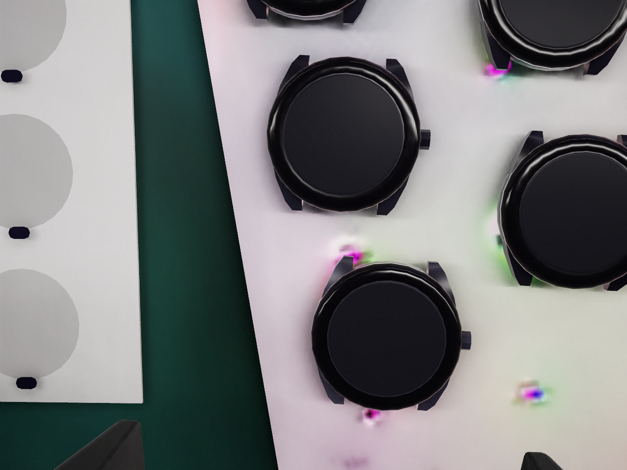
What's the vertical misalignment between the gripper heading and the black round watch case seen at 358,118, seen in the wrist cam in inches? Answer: Up 0.9 inches
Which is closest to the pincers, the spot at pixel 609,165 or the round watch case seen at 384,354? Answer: The round watch case seen at 384,354
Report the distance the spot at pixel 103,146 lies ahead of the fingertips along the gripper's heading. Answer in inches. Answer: 4.5 inches
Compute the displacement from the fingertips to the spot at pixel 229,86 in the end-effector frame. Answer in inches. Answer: Left 1.3 inches / up 1.1 inches / forward 4.3 inches
